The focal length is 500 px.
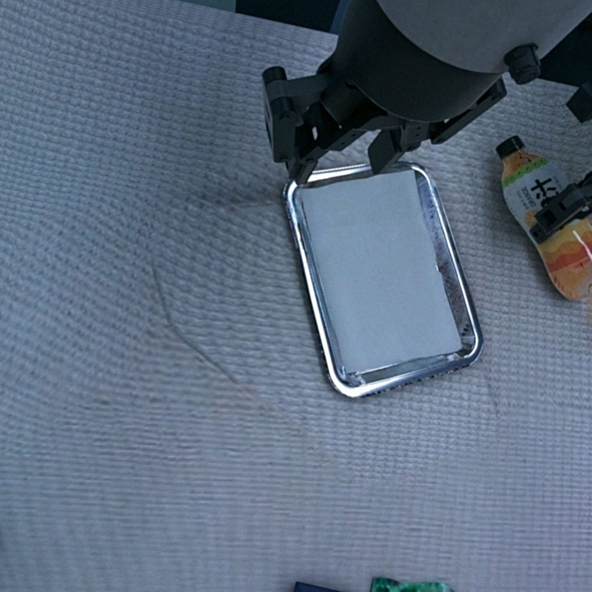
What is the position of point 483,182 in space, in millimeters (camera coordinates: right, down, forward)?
(238, -144, 630)

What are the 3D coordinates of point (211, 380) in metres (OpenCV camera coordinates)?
(-0.088, 0.087, 0.517)

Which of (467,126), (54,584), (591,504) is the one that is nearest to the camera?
(54,584)

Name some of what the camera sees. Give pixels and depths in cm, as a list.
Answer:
- metal tray (469, 320): 56.9 cm
- white rectangular sheet (360, 261): 57.3 cm

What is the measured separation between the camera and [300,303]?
1.811 ft

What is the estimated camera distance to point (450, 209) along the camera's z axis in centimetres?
61.3

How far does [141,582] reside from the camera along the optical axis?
467mm

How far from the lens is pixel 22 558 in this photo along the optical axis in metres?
0.45

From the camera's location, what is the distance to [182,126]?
572mm

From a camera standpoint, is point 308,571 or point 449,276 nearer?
point 308,571

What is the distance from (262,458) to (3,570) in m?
0.25

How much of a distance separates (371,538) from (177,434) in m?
0.23

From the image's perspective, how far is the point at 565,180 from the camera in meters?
0.57

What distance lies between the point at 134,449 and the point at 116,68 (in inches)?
16.58

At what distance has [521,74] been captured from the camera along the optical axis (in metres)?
0.17

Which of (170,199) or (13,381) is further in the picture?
(170,199)

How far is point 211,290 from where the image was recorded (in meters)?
0.54

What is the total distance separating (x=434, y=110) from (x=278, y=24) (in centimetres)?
48.8
